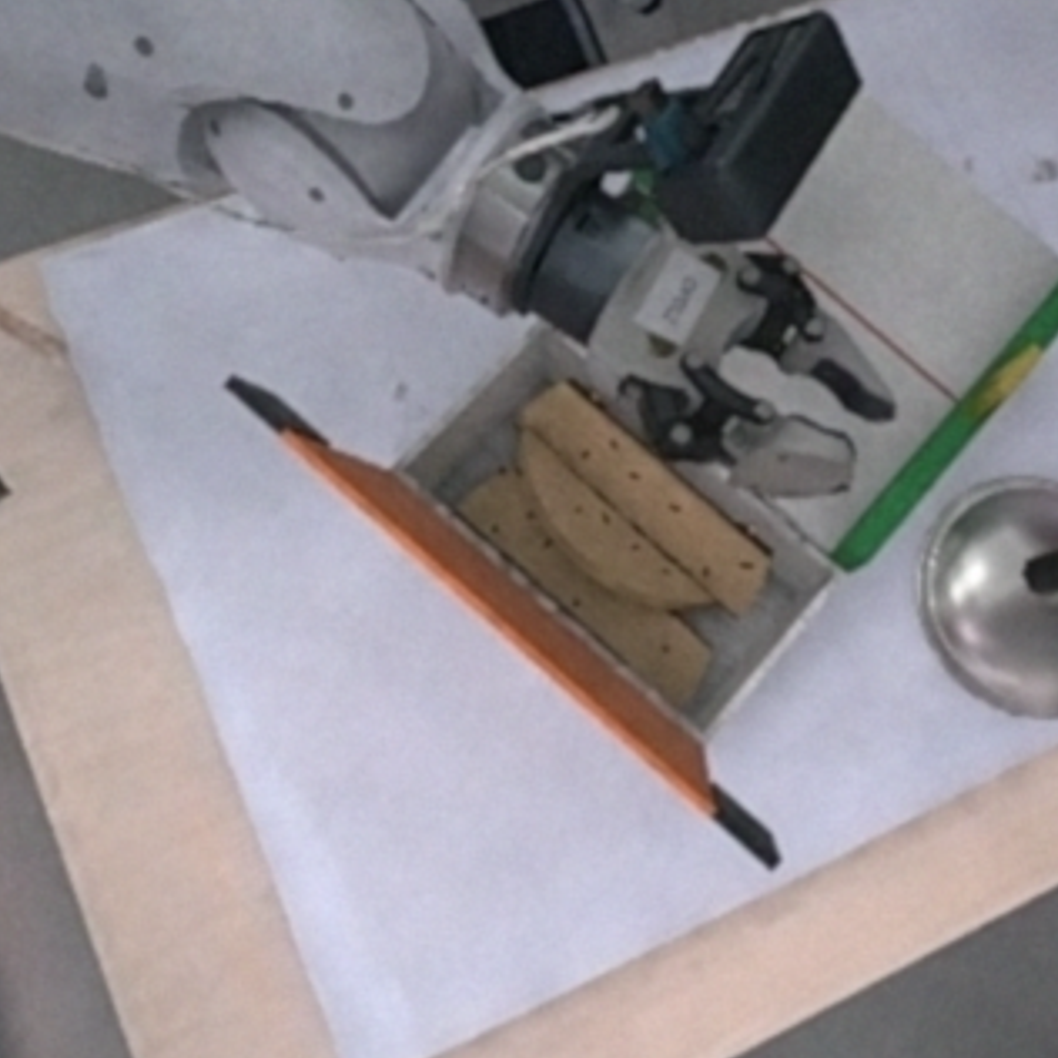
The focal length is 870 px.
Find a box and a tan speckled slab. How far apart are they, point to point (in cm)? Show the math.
Box: at (446, 463), depth ~ 48.7 cm
Tan speckled slab: at (621, 480), depth ~ 48.3 cm
Difference across the image ~ 9.8 cm
Depth difference = 48.7 - 48.3 = 0.4 cm
Straight-line distance = sqrt(difference across the image**2 + depth difference**2) = sqrt(9.8**2 + 0.4**2) = 9.8 cm
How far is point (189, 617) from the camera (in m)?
0.48
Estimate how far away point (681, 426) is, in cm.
33.7
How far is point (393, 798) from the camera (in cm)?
47.3
